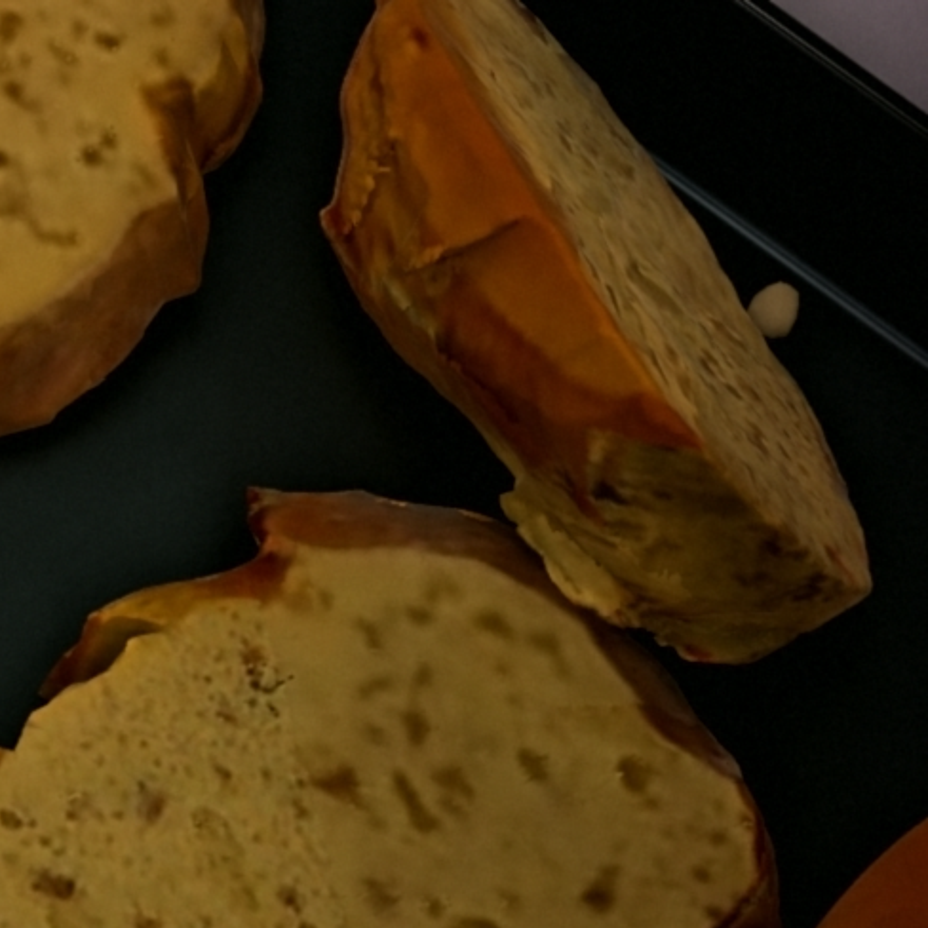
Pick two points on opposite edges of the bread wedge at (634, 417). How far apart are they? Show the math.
True size ≈ 9.7 cm
Edge pixels: (366, 28), (789, 642)
Apparent size = √((789 − 366)² + (642 − 28)²) = 746 px
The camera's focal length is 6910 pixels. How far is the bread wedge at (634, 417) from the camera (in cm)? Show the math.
Depth = focal length × true size ÷ apparent size = 6910 × 9.7 ÷ 746 = 89.8 cm
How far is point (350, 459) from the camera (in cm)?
92.1
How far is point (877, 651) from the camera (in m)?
0.921
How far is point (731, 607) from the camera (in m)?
0.882
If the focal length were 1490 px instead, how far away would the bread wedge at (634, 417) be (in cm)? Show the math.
Depth = focal length × true size ÷ apparent size = 1490 × 9.7 ÷ 746 = 19.4 cm
